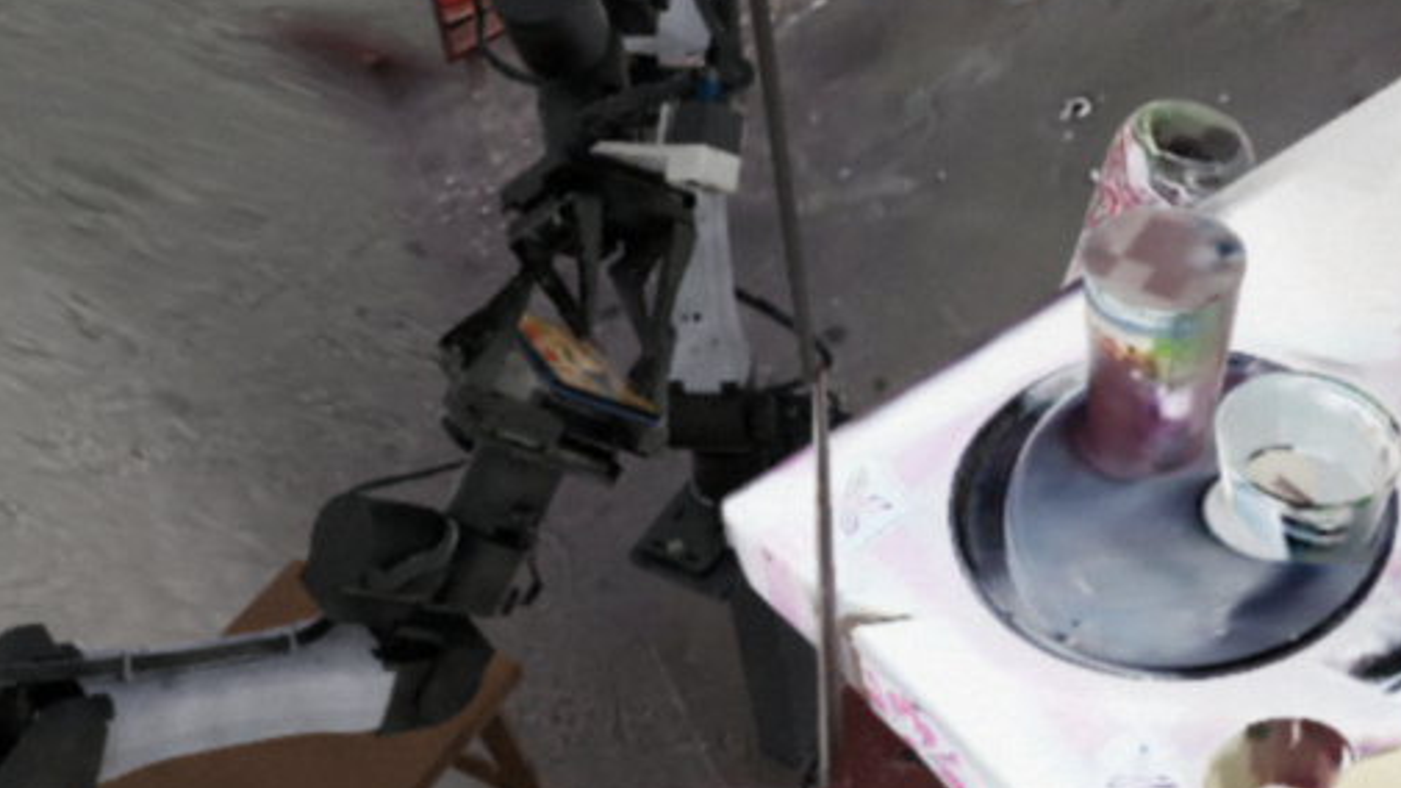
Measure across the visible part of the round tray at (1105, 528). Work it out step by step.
Real span ≈ 26.5 cm
Edges: (957, 465), (1348, 620)
Apparent span = √((1348 − 957)² + (620 − 465)²) = 421 px
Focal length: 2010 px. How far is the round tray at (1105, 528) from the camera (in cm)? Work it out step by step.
Distance = focal length × real span / apparent span = 2010 × 26.5 / 421 = 126.5 cm
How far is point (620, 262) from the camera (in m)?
1.199
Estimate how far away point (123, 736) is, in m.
1.079
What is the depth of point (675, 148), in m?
1.105
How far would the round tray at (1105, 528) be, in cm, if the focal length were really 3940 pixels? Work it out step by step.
Distance = focal length × real span / apparent span = 3940 × 26.5 / 421 = 248.0 cm
